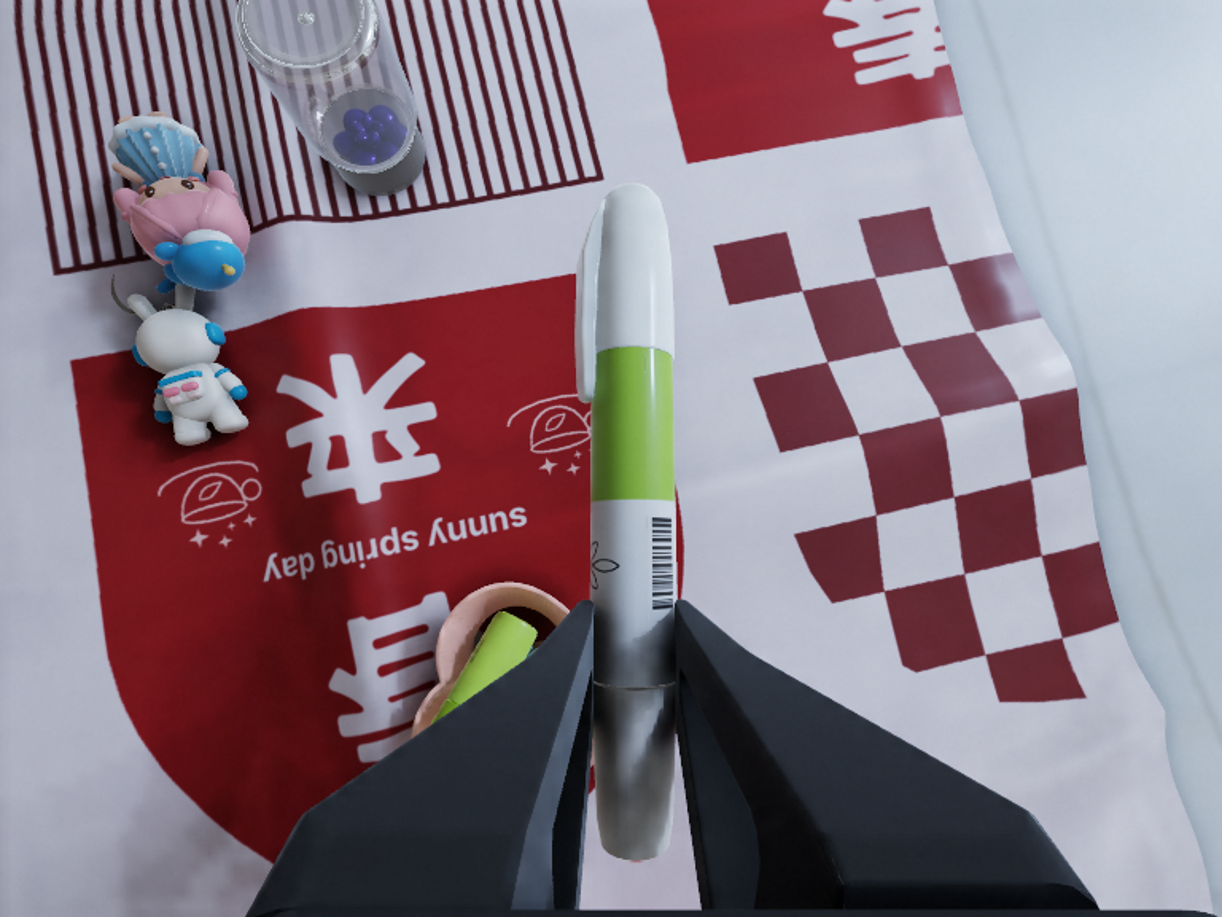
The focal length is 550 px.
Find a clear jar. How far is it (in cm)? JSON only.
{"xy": [315, 86], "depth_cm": 16.1}
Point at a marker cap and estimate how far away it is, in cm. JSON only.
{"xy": [624, 284], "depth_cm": 11.8}
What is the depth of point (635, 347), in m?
0.116
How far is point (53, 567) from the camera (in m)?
0.199
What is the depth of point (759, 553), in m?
0.207
